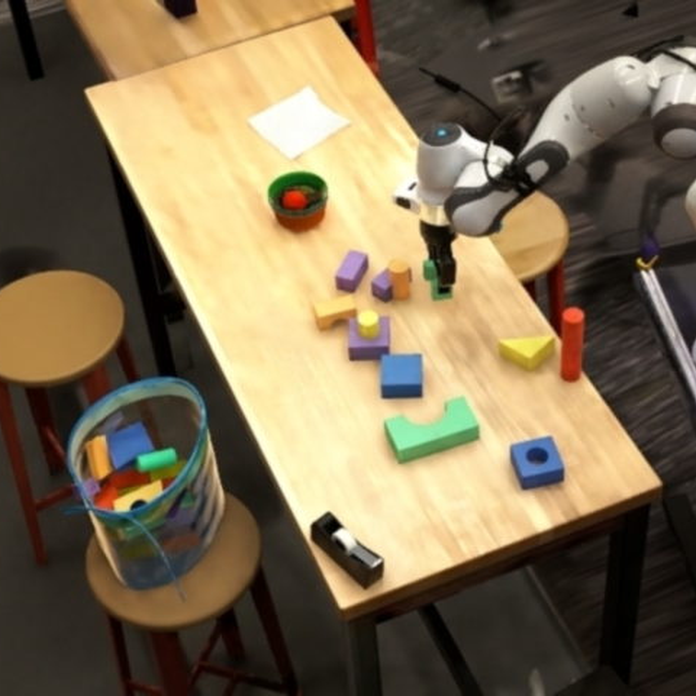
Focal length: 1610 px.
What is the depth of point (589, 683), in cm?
302.4
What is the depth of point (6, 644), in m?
3.781
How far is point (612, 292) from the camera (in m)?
4.444
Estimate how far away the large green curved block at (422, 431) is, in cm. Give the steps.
Actual size ~ 15.7 cm
Edge pixels: (390, 442), (475, 416)
Size in the image = sqrt((475 - 390)**2 + (442 - 416)**2) = 89 px
Depth = focal length * actual size / size in the image = 1610 * 15.7 / 89 = 284.0 cm
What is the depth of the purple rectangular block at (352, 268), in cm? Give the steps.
Actual size ~ 8.6 cm
Edge pixels: (341, 289), (362, 252)
Size in the image = sqrt((362 - 341)**2 + (289 - 252)**2) = 43 px
Depth = focal length * actual size / size in the image = 1610 * 8.6 / 43 = 322.0 cm
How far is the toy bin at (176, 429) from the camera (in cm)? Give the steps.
Actual size ~ 39.8 cm
Edge pixels: (134, 589), (155, 378)
Size in the image = sqrt((155 - 134)**2 + (589 - 378)**2) = 212 px
Depth = focal length * actual size / size in the image = 1610 * 39.8 / 212 = 302.3 cm
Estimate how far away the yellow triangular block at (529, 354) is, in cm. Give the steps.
Actual size ~ 9.5 cm
Edge pixels: (499, 354), (551, 354)
Size in the image = 551 - 499 = 52 px
Depth = focal length * actual size / size in the image = 1610 * 9.5 / 52 = 294.1 cm
